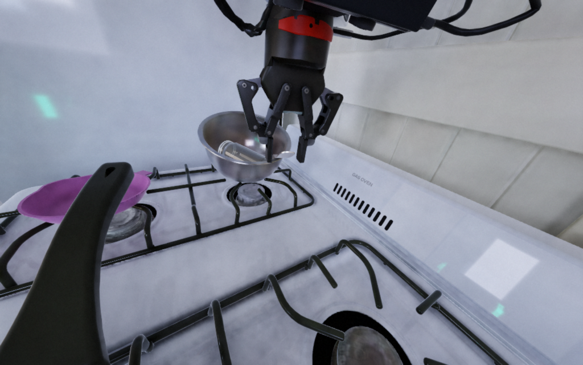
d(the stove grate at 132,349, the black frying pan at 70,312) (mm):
56
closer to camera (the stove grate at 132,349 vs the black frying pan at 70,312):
black frying pan
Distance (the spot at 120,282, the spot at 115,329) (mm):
51
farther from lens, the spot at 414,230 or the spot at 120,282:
spot at 414,230
